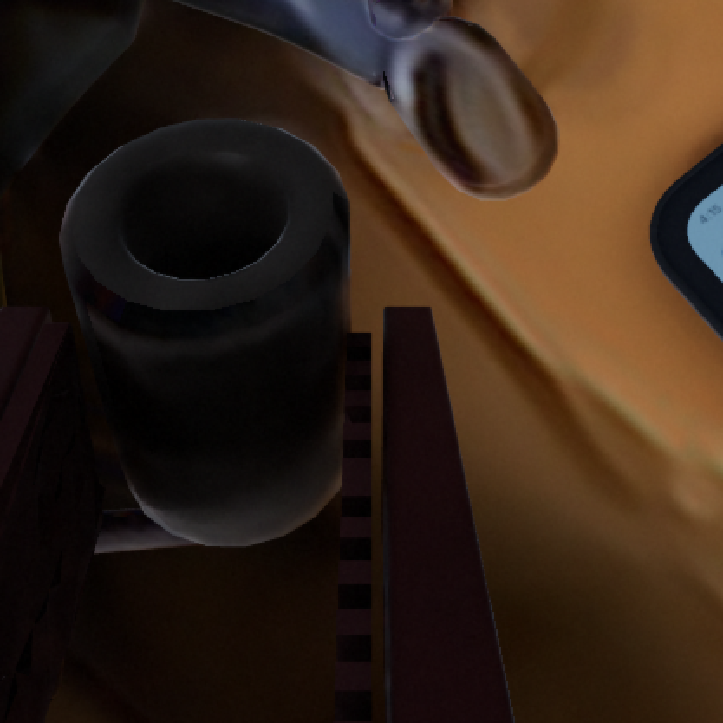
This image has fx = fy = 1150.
Which sits in front relative to the camera, pixel <117, 344> or pixel <73, 42>? Return JSON.
Answer: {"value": "pixel <117, 344>"}
Could you work out the distance between the socket at <252, 274> and pixel <401, 562>? (Unit: m) Return JSON.
Answer: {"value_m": 0.025}
how far is pixel <619, 631> from pixel <488, 496> in real life
(Unit: m) Return JSON.
Answer: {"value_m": 0.031}
